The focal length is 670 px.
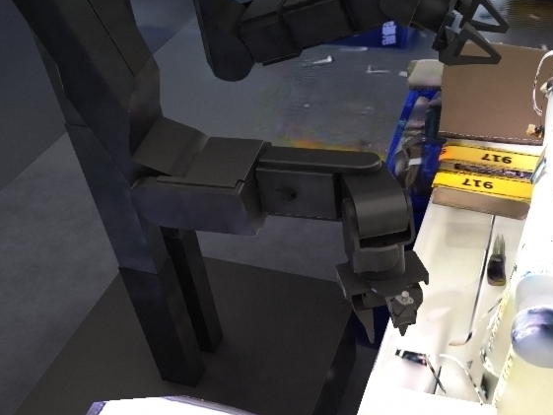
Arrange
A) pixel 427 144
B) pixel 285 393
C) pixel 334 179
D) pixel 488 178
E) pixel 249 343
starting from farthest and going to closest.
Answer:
pixel 427 144 → pixel 249 343 → pixel 285 393 → pixel 488 178 → pixel 334 179

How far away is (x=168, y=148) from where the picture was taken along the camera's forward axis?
88.0cm

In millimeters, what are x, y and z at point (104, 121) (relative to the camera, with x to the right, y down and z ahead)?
(-197, -98, 821)

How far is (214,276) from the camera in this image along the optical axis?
1705 mm

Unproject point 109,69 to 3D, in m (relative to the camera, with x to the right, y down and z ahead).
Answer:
(-0.177, -0.147, 0.764)

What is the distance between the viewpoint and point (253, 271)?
1.702 meters

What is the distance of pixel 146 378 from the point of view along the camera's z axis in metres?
1.491

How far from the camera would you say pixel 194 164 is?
0.856 metres

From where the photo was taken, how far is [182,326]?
1.353 m

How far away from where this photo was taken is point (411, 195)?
1.672m

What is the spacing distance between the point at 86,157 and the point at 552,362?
756mm

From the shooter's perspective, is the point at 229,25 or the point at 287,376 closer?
the point at 229,25

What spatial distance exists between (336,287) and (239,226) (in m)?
0.819

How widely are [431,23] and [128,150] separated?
1.625 ft

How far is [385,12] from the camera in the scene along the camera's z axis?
1.030m

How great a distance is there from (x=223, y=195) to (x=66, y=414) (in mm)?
857
